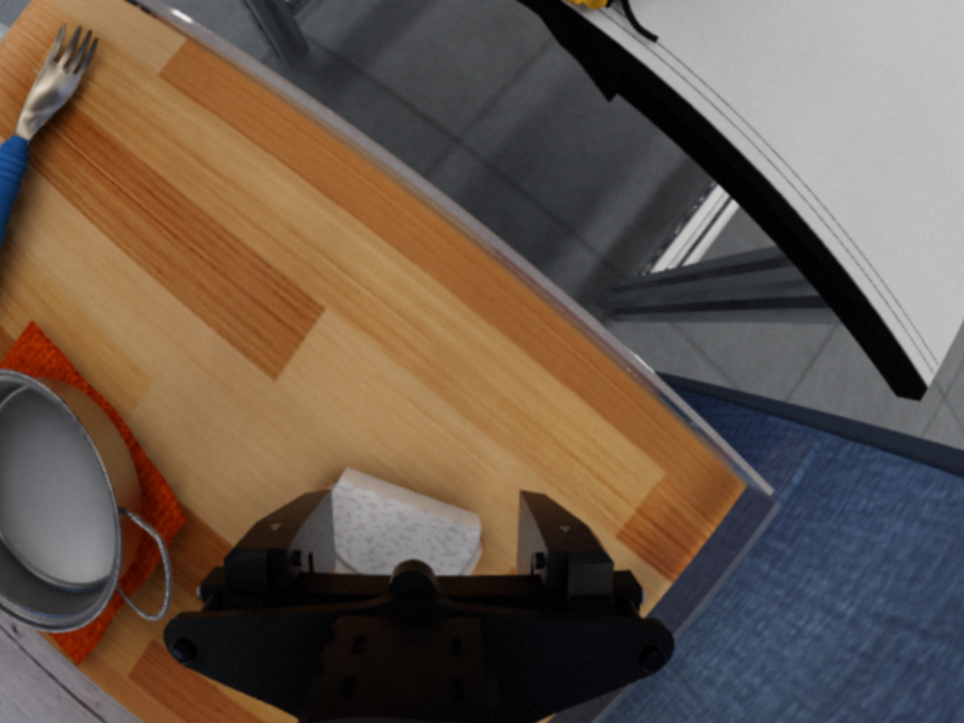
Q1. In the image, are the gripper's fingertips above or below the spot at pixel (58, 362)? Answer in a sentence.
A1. The gripper's fingertips appear below the spot at pixel (58, 362) in the image.

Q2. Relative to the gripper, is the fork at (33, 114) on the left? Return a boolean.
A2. true

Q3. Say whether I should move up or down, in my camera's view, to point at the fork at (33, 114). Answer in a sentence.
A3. To face the fork at (33, 114) head-on, the arm should shift in its camera frame up.

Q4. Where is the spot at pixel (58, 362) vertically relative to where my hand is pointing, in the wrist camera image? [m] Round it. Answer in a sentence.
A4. Relative to where the jaws point in the wrist view, the spot at pixel (58, 362) is 0.05 m up.

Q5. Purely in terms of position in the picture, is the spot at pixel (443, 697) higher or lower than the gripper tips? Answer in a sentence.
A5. In the picture, the spot at pixel (443, 697) appears lower than the gripper tips.

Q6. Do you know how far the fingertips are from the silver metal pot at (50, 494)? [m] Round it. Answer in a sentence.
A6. The silver metal pot at (50, 494) is located 0.16 m from the end effector's fingertips.

